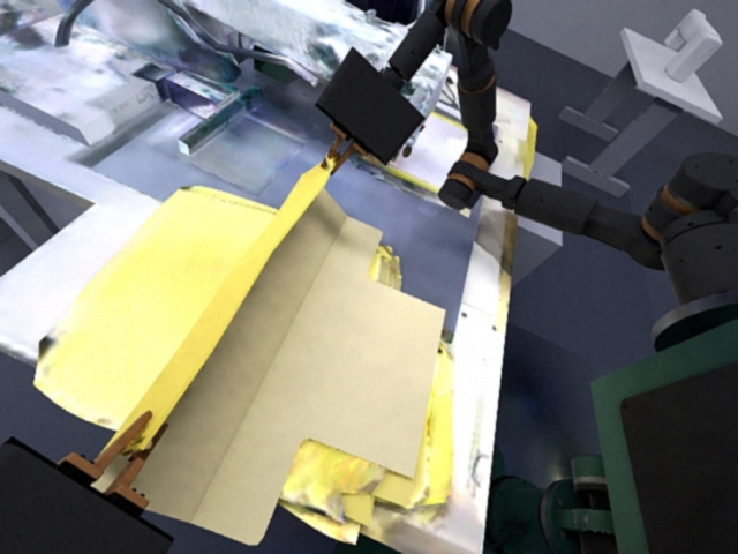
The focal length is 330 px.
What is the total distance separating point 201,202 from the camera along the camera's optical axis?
0.664 m

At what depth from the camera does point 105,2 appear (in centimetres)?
76.9

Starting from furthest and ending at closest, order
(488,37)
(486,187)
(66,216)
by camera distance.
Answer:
(66,216) > (486,187) > (488,37)

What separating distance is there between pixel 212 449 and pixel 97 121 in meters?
0.702

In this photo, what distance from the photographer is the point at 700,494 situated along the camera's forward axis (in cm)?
29.9

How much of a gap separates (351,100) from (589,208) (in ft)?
1.417

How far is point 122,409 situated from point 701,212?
81.3cm

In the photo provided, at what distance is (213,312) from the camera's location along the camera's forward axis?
41.4 cm

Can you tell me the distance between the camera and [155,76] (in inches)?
31.41

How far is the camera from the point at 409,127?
511 mm

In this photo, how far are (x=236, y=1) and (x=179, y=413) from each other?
30.58 inches

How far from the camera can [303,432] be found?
48.6 cm

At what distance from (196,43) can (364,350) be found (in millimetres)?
778

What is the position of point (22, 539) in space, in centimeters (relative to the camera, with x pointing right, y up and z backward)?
(-21.2, -16.0, -20.4)

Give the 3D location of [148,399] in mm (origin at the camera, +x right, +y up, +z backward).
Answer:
(-240, -133, -363)

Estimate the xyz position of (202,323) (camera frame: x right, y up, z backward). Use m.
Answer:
(-0.209, -0.059, -0.420)

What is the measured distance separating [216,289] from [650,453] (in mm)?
626

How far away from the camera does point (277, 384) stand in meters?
0.510

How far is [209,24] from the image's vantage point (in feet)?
2.592

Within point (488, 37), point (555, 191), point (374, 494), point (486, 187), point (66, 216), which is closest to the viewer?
point (488, 37)

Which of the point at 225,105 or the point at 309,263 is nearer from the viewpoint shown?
the point at 309,263

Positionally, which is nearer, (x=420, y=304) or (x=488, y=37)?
(x=488, y=37)

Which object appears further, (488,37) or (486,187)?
(486,187)
